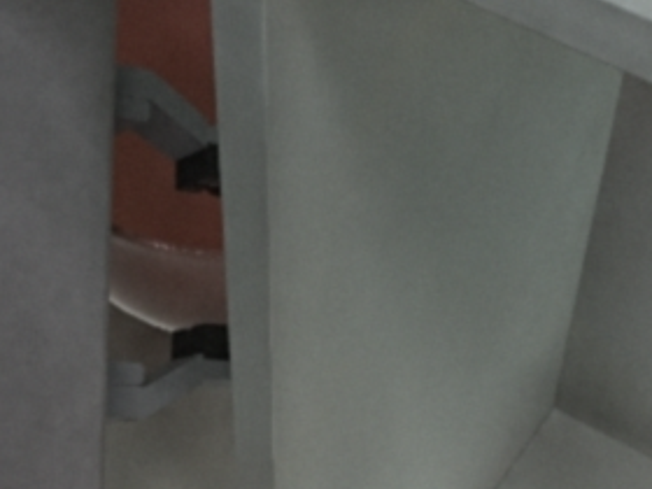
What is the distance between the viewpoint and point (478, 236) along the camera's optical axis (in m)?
0.416

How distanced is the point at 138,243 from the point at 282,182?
11.7 cm

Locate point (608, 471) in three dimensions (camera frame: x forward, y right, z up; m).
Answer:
(0.584, 0.114, -0.092)

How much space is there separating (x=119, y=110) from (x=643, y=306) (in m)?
0.243

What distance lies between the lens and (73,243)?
1.163 feet

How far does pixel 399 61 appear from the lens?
0.314 m

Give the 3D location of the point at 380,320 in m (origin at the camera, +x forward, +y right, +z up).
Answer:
(0.376, 0.014, -0.019)

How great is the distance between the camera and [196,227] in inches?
19.72

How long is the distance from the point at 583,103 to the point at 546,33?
0.232 m

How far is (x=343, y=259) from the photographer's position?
13.24 inches

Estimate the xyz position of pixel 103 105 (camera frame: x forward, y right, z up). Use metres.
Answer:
(0.366, -0.053, 0.033)

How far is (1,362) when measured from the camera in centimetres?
34.1

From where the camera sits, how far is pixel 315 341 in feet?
1.127

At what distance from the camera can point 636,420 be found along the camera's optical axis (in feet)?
1.922

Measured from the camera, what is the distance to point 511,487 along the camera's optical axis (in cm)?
57.8

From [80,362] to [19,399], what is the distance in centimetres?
1.7
